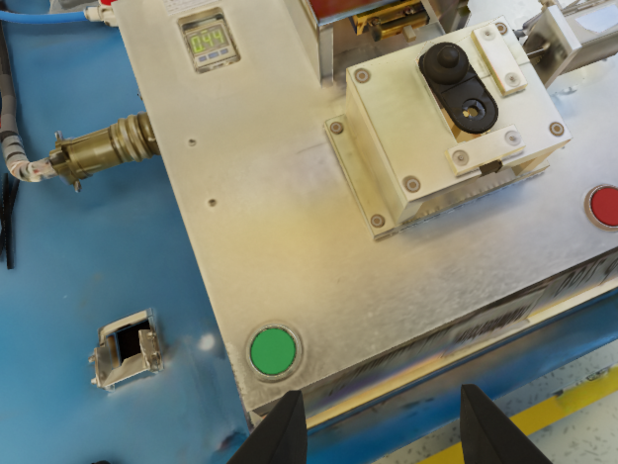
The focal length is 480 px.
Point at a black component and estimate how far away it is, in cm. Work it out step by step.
Position in the image: (450, 84)
Opposite edges: (431, 46), (484, 132)
Apparent size = sqrt((484 - 431)^2 + (132 - 46)^2) = 101 px
Actual size ≈ 5.3 cm
Distance from the camera = focal length * actual size / apparent size = 480 * 5.3 / 101 = 25.2 cm
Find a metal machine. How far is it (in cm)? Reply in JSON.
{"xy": [406, 112], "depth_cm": 24.9}
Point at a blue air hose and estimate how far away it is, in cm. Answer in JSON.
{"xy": [66, 17], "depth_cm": 56.3}
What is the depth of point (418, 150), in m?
0.243
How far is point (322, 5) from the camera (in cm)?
25.1
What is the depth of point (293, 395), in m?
0.098
